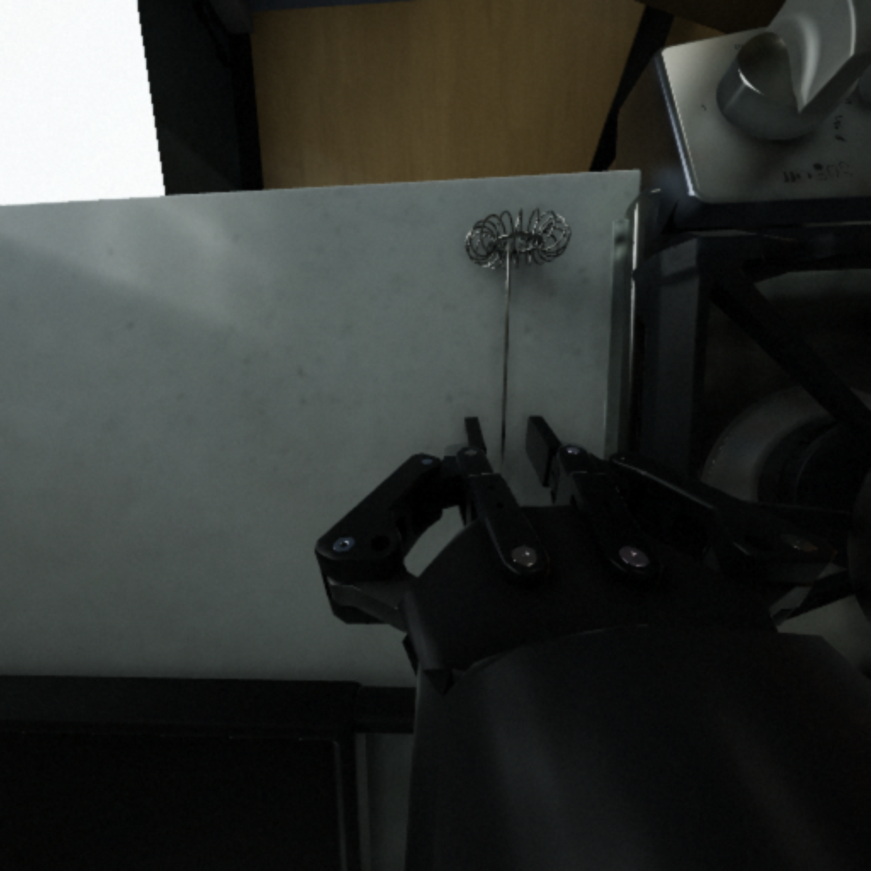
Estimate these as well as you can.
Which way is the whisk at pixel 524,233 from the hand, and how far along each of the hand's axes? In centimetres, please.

0.4 to the right / 9.5 up / 1.4 forward

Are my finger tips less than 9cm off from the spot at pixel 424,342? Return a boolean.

true

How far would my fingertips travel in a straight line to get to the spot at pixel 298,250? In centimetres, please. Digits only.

15.8

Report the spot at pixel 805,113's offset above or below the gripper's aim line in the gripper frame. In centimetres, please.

14.1 up

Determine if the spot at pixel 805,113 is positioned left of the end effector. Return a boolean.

false

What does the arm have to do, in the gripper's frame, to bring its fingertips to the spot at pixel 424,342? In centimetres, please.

4.4 to the left / 4.3 up / 3.3 forward

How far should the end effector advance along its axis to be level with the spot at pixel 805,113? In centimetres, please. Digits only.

3.1

